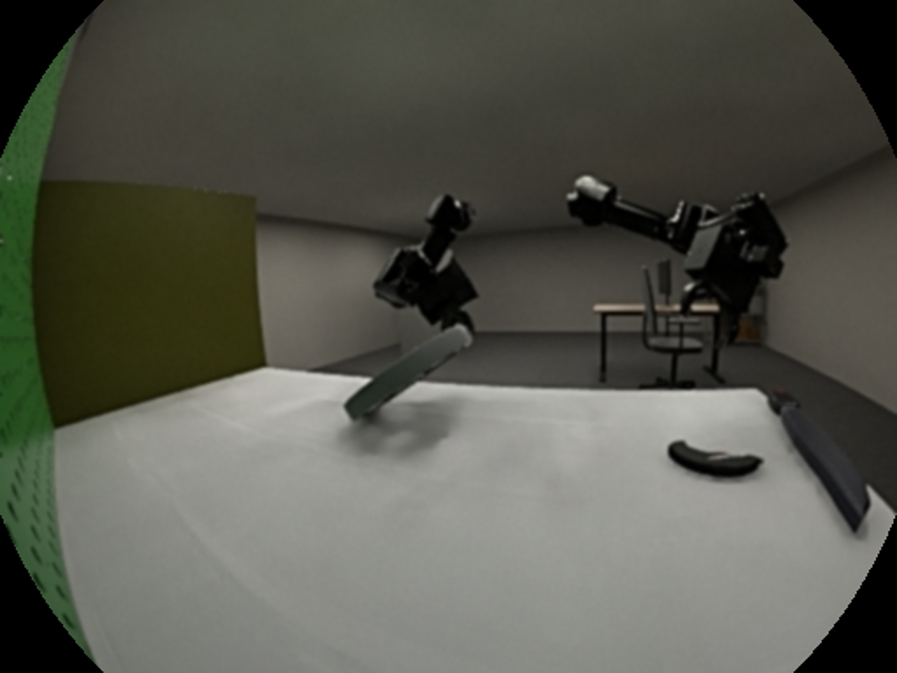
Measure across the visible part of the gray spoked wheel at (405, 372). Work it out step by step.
Real span ≈ 26.2 cm
Opposite edges: (347, 411), (467, 331)
Apparent span = √((467 - 347)² + (411 - 331)²) = 144 px
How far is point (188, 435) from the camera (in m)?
0.561
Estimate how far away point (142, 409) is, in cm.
70.3
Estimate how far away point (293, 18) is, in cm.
81.9
